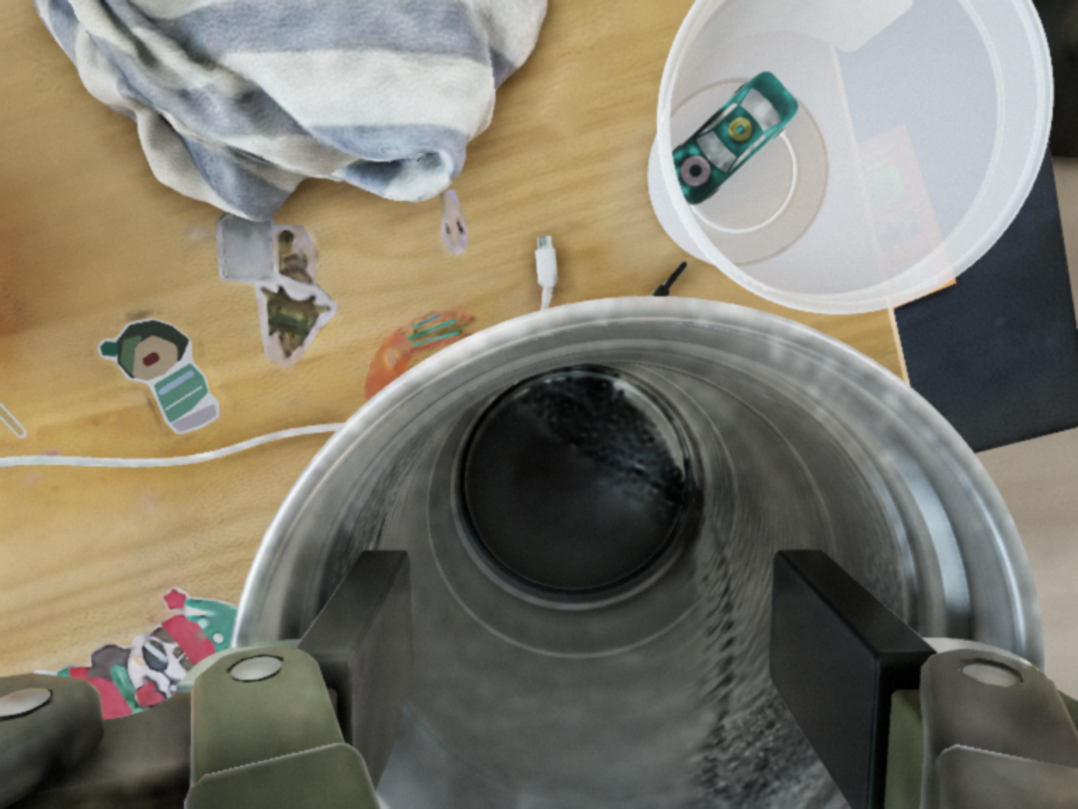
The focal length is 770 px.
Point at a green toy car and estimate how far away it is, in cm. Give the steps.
Location: (712, 159)
Endpoints: (710, 117), (749, 159)
Size in the image = √((749 - 710)² + (159 - 117)²) = 57 px
Physical size ≈ 2.6 cm
Depth = focal length × physical size / size in the image = 770 × 2.6 / 57 = 35.1 cm
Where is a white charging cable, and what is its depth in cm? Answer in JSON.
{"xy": [6, 464], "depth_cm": 31.7}
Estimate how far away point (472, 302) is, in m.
0.375
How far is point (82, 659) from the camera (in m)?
0.410
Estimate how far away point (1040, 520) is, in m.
1.356
